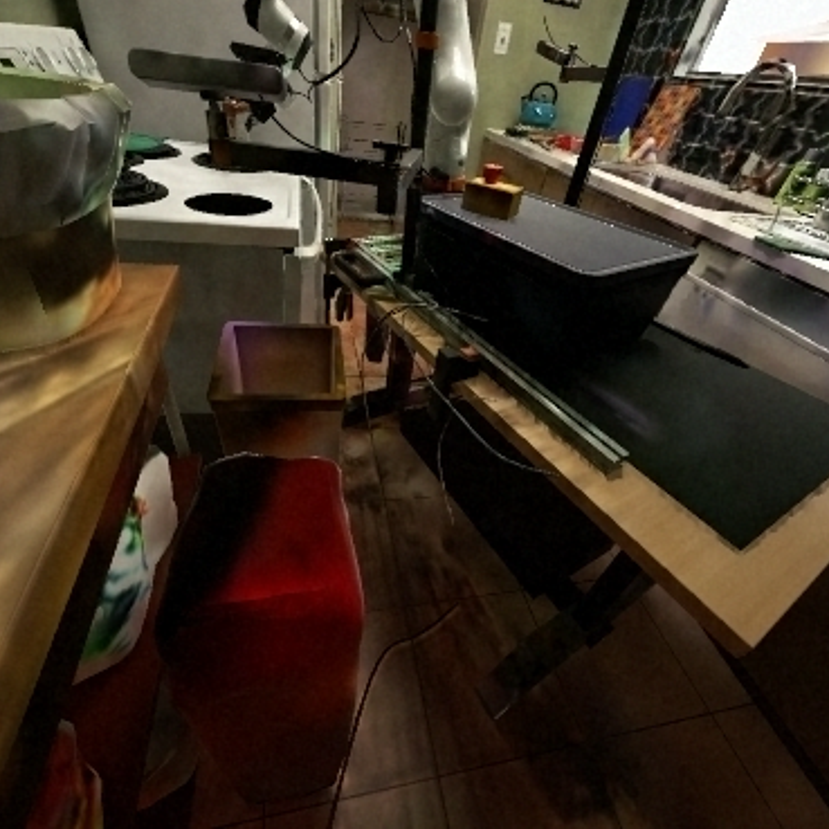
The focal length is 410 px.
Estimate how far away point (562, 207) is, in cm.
101.1
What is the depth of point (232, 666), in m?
0.35
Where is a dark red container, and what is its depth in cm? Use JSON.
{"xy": [230, 598], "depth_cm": 33.4}
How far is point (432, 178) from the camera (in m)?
1.06
